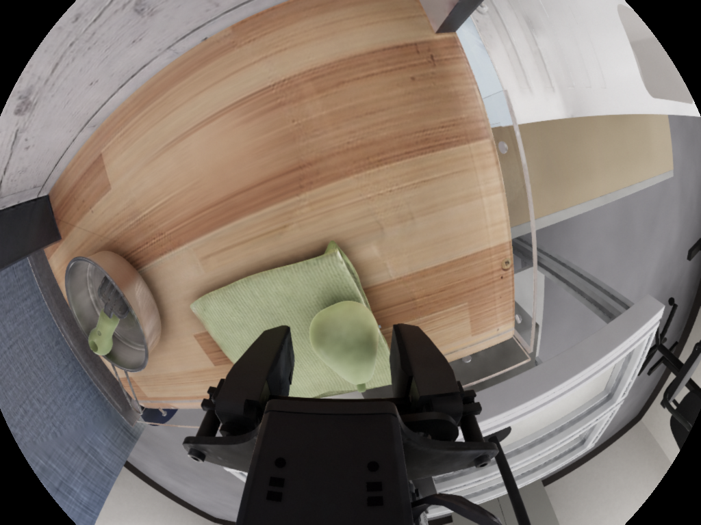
**Let me know the depth of the grey-edged beige panel at pixel x=570, y=212.**
roughly 20.6 centimeters

**which of the light green fruit at pixel x=349, y=351 and the spot at pixel x=563, y=456 does the camera see from farther away**
the spot at pixel x=563, y=456

**Tell me how far it is between the grey-edged beige panel at pixel x=570, y=212 and the light green fruit at pixel x=349, y=351.**
roughly 26.9 centimeters

**camera to the spot at pixel x=324, y=515 distance pls**
roughly 2.6 centimeters

**How far off is the spot at pixel x=549, y=291 from whoever took this picture?**
roughly 75.0 centimeters

**Determine whether the spot at pixel x=419, y=422 is located at a distance greater than 9 centimeters from the camera. (yes/no)**
no

**Tell me the distance from the camera to the spot at pixel x=81, y=266.**
roughly 12.7 centimeters

